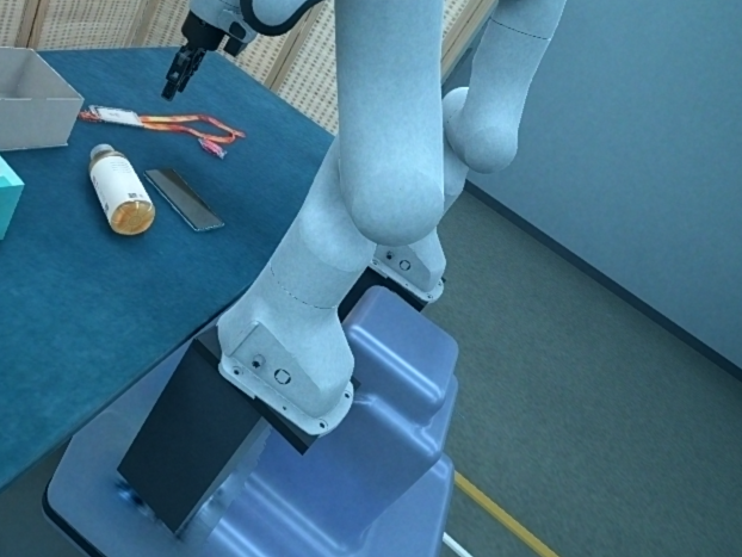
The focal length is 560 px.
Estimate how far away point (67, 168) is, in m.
0.935
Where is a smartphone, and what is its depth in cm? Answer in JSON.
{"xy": [161, 180], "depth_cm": 102.8}
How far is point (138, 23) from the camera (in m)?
1.995
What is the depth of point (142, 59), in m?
1.457
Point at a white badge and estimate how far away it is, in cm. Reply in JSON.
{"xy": [99, 113], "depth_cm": 111.9}
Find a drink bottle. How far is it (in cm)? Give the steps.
Position in the image: (130, 195)
Edge pixels: (100, 202), (140, 182)
Size in the image = √((140 − 100)² + (202 − 182)²) = 45 px
Real size ≈ 6.7 cm
Distance from the camera = focal length × real size ÷ size in the image = 560 × 6.7 ÷ 45 = 83.4 cm
